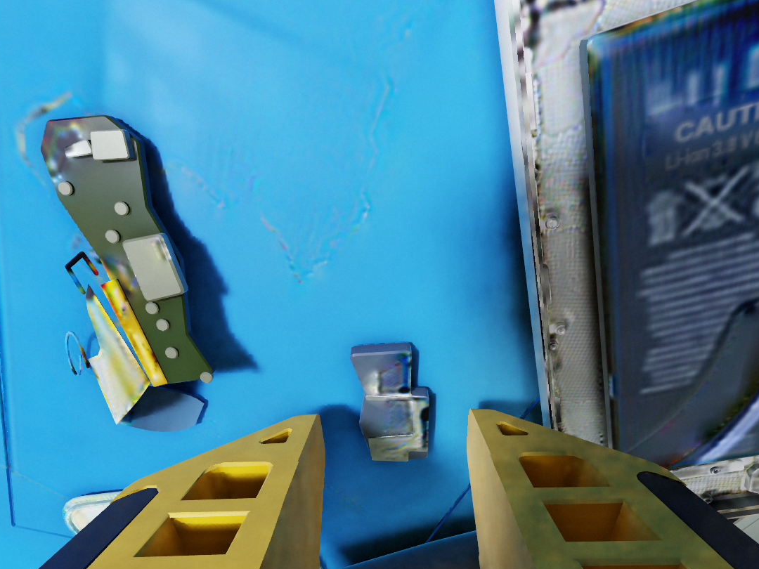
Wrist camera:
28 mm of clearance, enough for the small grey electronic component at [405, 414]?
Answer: Yes
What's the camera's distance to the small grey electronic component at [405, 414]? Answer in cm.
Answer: 9.6 cm, roughly.
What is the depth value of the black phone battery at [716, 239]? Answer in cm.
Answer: Roughly 7.1 cm.
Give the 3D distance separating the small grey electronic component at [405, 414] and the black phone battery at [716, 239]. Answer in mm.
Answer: Somewhere around 68 mm.
